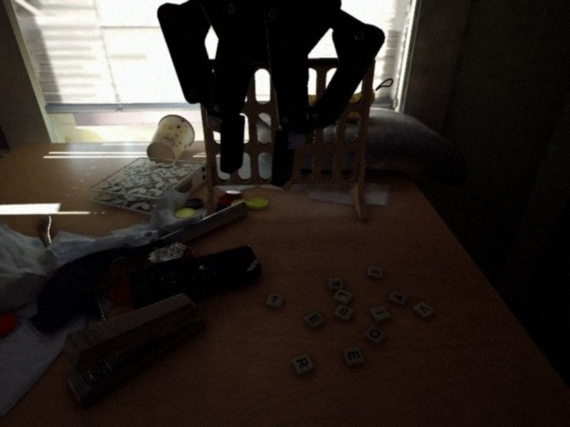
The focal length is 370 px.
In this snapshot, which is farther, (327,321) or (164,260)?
(164,260)

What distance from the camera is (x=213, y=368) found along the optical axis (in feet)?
1.27

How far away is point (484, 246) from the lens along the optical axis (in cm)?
123.4

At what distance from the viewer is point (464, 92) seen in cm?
96.4

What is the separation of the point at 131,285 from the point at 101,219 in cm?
22.8

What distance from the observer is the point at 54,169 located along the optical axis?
80.1cm

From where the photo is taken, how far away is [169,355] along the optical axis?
0.40m

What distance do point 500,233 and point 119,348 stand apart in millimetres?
1206

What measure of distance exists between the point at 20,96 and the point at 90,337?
825 mm

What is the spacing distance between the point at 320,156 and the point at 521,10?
0.67m

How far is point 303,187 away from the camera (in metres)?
0.72

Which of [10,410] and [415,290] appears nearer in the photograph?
[10,410]

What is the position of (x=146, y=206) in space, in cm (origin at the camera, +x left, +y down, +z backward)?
(24.2, -1.2, -65.5)

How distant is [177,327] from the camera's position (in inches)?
15.94

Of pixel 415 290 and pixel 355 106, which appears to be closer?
pixel 415 290

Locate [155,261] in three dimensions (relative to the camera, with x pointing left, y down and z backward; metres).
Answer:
(0.174, 0.064, -0.503)

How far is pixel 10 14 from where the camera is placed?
822 mm
